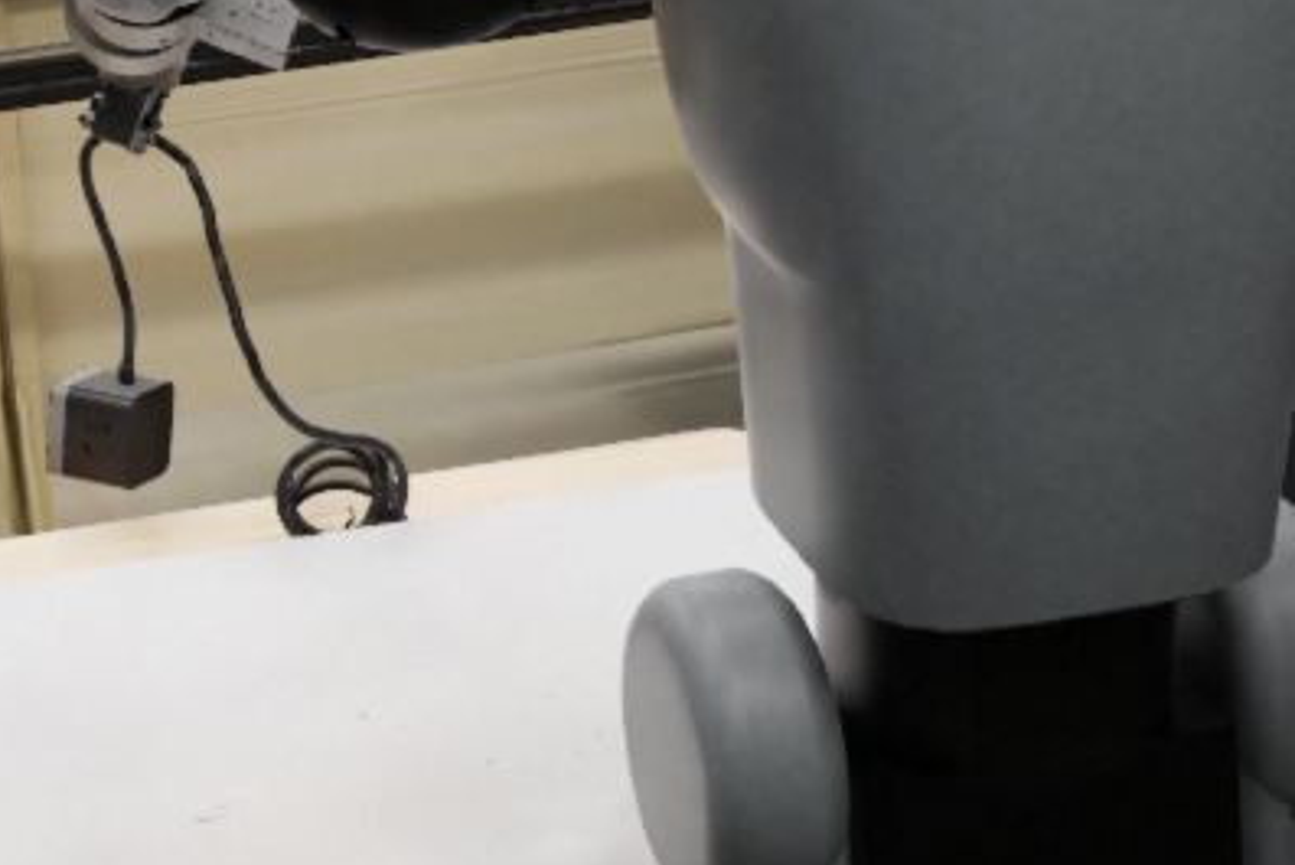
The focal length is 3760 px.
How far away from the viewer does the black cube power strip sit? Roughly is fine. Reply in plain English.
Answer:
Around 2.3m.
